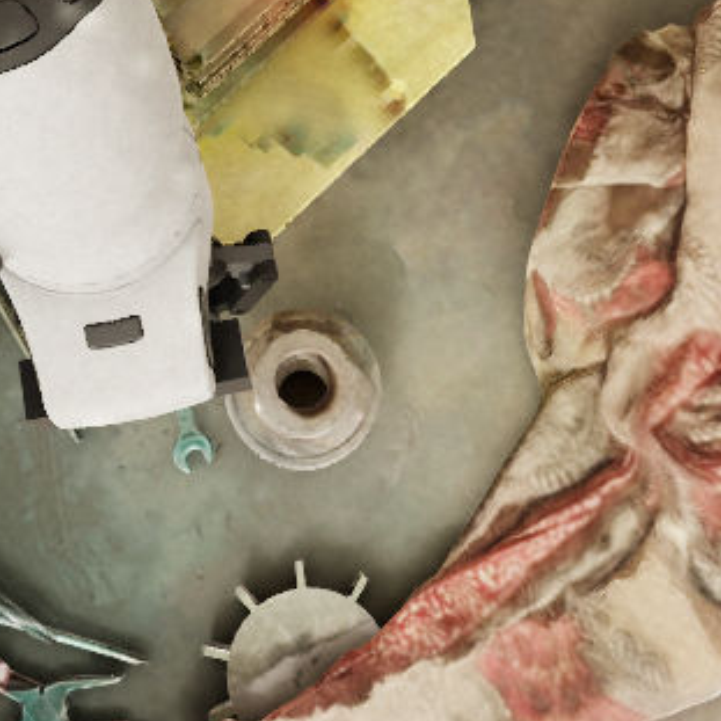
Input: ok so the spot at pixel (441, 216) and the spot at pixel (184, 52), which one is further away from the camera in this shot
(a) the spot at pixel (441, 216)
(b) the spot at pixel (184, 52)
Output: a
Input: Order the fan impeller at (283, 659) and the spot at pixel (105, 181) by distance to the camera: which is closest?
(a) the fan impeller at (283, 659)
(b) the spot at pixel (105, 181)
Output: b
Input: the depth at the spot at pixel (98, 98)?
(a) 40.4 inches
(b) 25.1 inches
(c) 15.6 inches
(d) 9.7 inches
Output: d
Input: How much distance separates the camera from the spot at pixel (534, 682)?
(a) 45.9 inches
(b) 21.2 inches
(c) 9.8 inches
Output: b
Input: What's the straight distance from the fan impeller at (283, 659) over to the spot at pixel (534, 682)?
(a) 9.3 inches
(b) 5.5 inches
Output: b
